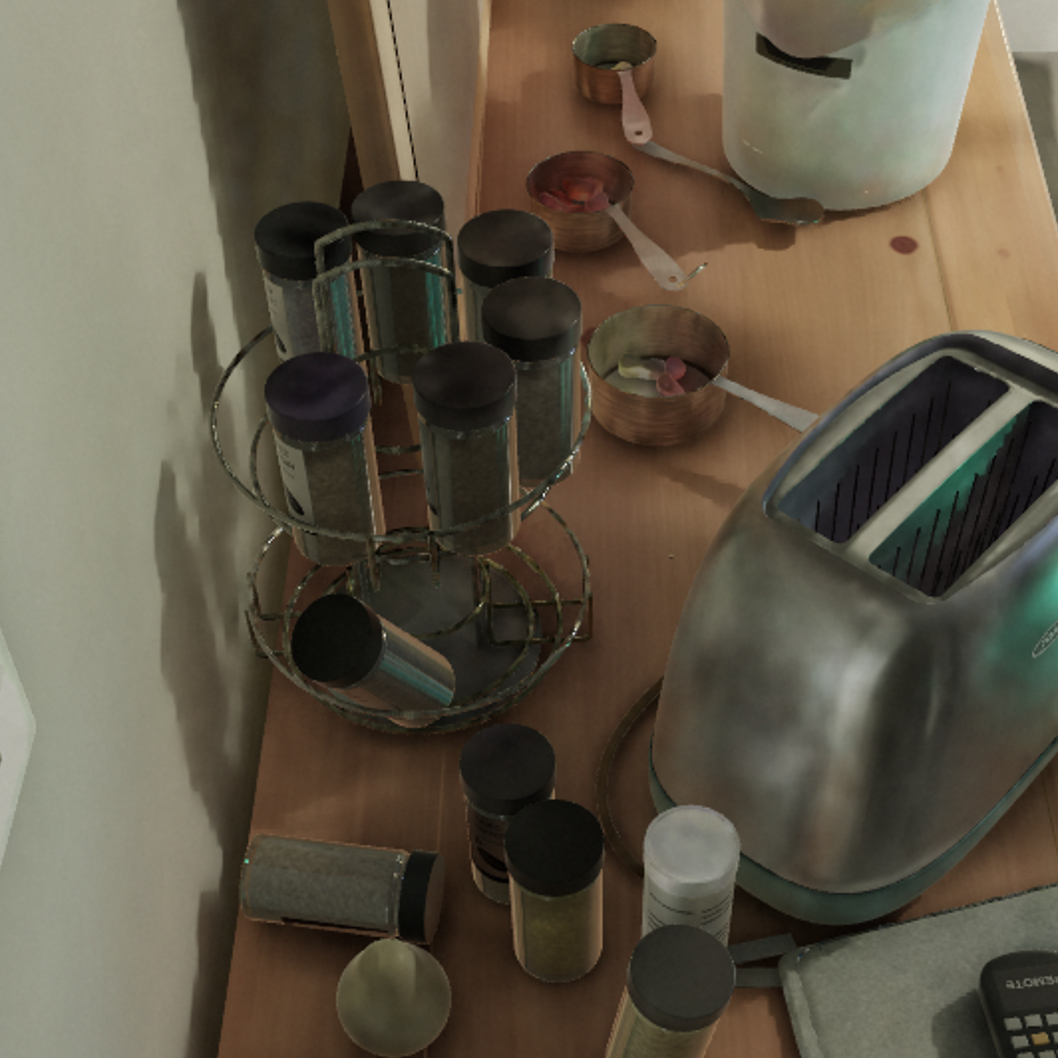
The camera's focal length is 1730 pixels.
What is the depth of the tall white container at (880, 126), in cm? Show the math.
True size ≈ 16.0 cm
Edges: (721, 88), (966, 88)
Size in pixels = 966 - 721 = 245 px
Depth = focal length × true size / size in pixels = 1730 × 16.0 / 245 = 113.0 cm
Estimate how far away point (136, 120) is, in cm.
69.5
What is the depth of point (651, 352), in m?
1.086
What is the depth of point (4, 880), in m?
0.542
